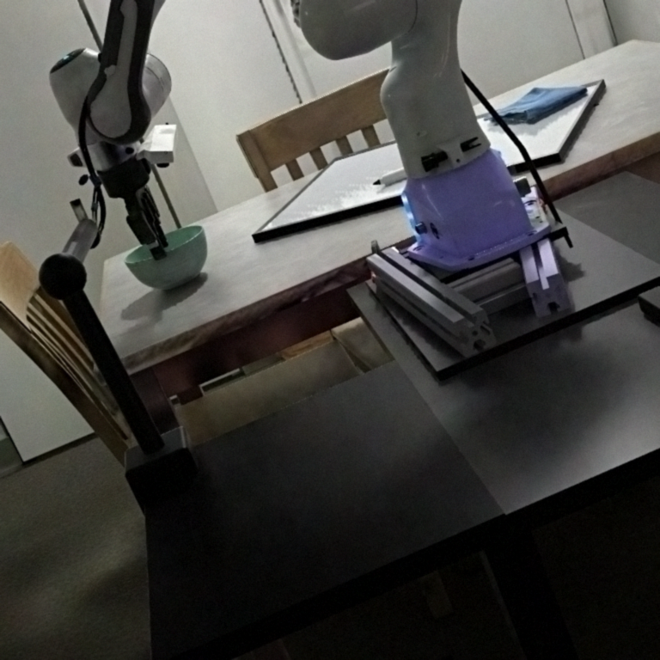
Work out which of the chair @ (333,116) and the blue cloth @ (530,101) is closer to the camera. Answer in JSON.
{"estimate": "blue cloth"}

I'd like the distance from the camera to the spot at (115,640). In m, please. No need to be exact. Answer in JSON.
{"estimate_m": 2.8}

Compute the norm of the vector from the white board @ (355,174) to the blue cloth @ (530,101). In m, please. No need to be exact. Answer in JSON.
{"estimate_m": 0.4}

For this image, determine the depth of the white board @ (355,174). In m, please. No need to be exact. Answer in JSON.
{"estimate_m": 2.4}

